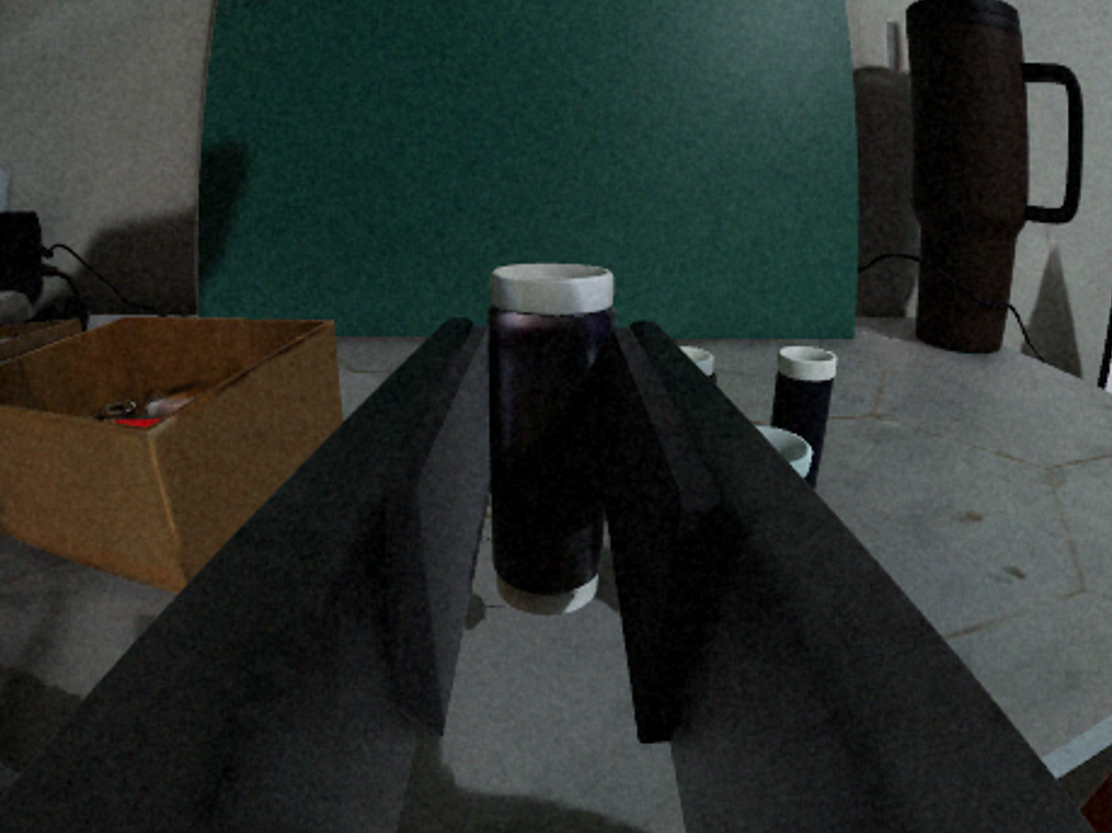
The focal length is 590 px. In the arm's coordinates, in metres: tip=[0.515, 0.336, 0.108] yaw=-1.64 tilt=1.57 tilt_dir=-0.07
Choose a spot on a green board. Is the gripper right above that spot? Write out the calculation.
Green board: at (497, 90)
Spot straight below the gripper: (544, 711)
Offset right in the image ≈ -0.039 m
Offset up in the image ≈ 0.336 m
Image right, in the arm's axes = (cos(yaw), sin(yaw)) = (cos(-1.64), sin(-1.64)) = (-0.069, -0.998)
Image up, in the arm's axes = (-sin(yaw), cos(yaw)) = (0.998, -0.069)
Move = offset right × image right + offset up × image up = -0.039 × (-0.069, -0.998) + 0.336 × (0.998, -0.069) = (0.338, 0.016) m
Goal = tip + move = (0.515, 0.336) + (0.338, 0.016) = (0.853, 0.352) m
Distance to move = √(0.338² + 0.016²) = 0.338 m
Lined up (within 0.02 m)? 0.338 ≥ 0.02, so no
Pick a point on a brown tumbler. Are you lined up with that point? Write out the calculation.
Brown tumbler: at (982, 131)
Spot straight below the gripper: (544, 711)
Offset right in the image ≈ 0.304 m
Offset up in the image ≈ 0.261 m
Image right, in the arm's axes = (cos(yaw), sin(yaw)) = (cos(-1.64), sin(-1.64)) = (-0.069, -0.998)
Image up, in the arm's axes = (-sin(yaw), cos(yaw)) = (0.998, -0.069)
Move = offset right × image right + offset up × image up = 0.304 × (-0.069, -0.998) + 0.261 × (0.998, -0.069) = (0.240, -0.321) m
Goal = tip + move = (0.515, 0.336) + (0.240, -0.321) = (0.755, 0.015) m
Distance to move = √(0.240² + (-0.321)²) = 0.401 m
Lined up (within 0.02 m)? 0.401 ≥ 0.02, so no
